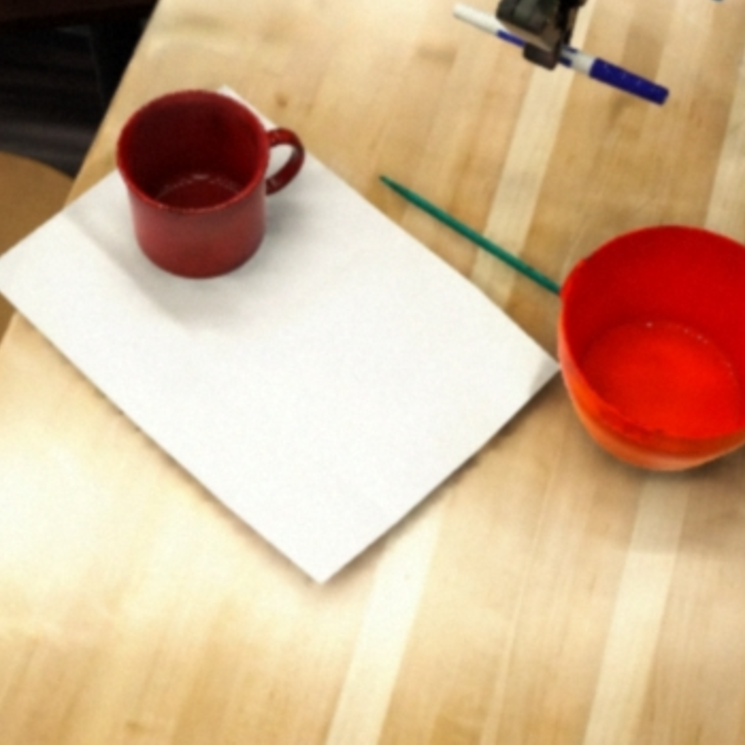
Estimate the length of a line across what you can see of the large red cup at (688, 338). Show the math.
True size ≈ 14.2 cm
Edge pixels: (627, 461), (737, 242)
Size in pixels = sqrt((737 - 627)^2 + (461 - 242)^2) = 245 px
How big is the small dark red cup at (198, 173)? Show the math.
True size ≈ 11.2 cm
Edge pixels: (151, 263), (237, 100)
Size in pixels = sqrt((237 - 151)^2 + (263 - 100)^2) = 184 px
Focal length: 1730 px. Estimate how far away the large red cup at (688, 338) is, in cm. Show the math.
Depth = focal length * true size / size in pixels = 1730 * 14.2 / 245 = 100.3 cm
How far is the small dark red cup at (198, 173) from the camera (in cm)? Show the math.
Depth = focal length * true size / size in pixels = 1730 * 11.2 / 184 = 105.3 cm
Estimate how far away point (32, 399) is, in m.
1.009
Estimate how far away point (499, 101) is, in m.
1.127
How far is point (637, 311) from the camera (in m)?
1.038
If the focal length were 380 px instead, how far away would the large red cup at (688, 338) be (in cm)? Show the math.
Depth = focal length * true size / size in pixels = 380 * 14.2 / 245 = 22.0 cm
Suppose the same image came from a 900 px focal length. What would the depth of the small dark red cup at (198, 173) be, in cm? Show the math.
Depth = focal length * true size / size in pixels = 900 * 11.2 / 184 = 54.8 cm
